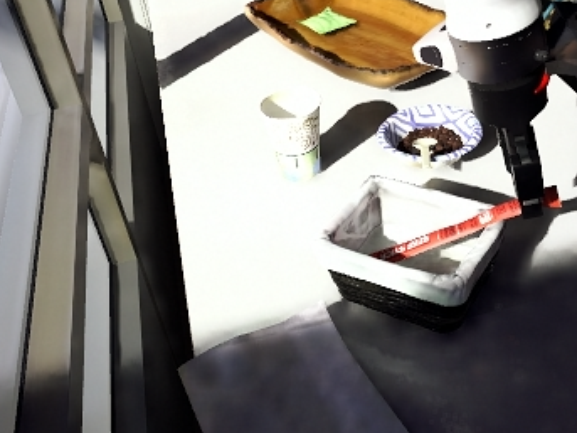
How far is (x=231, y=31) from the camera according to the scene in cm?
157.4

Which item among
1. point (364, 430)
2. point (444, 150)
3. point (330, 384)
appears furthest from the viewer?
point (444, 150)

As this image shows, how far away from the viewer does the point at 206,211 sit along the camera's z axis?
1093 mm

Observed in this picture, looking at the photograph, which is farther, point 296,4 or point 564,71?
point 296,4

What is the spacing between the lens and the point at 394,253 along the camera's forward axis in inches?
35.15

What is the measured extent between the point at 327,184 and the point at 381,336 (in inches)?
12.06

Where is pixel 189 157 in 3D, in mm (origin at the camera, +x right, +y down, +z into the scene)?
(-156, -93, 1213)

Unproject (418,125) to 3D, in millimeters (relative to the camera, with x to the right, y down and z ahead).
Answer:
(198, -139, 1165)

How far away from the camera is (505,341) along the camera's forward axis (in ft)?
2.714

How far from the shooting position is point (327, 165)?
1.140 metres

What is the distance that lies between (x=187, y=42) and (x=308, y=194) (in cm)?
61.4

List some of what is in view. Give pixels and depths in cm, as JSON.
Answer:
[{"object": "basket", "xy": [401, 302], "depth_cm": 85.0}, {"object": "red packet", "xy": [426, 240], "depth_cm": 87.6}, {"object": "white patterned paper cup", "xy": [298, 147], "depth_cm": 107.3}, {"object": "patterned paper bowl", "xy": [473, 127], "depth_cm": 110.3}]

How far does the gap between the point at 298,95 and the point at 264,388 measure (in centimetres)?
46.2

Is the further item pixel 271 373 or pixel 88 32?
pixel 88 32

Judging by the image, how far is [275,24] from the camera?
60.01 inches

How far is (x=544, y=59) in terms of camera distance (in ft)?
2.278

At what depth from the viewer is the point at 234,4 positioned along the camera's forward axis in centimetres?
168.6

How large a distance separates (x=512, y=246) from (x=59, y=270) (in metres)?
0.557
